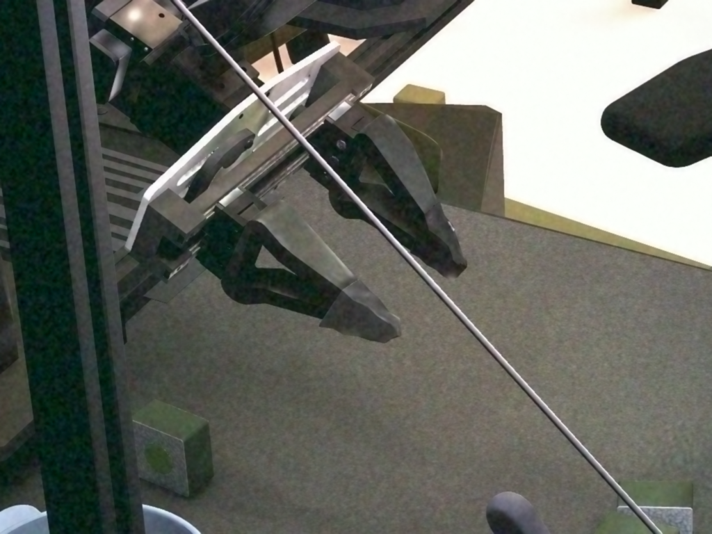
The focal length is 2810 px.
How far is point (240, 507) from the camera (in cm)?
143.8
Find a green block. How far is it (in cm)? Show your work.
Location: (170, 432)
Edge pixels: (168, 404), (177, 492)
Size in the image = √((177 − 168)² + (492 − 404)²) = 88 px
Real size ≈ 4.6 cm
Depth = focal length × real size ÷ size in the image = 2810 × 4.6 ÷ 88 = 146.9 cm
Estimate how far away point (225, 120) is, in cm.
124.7
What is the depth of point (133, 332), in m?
1.58
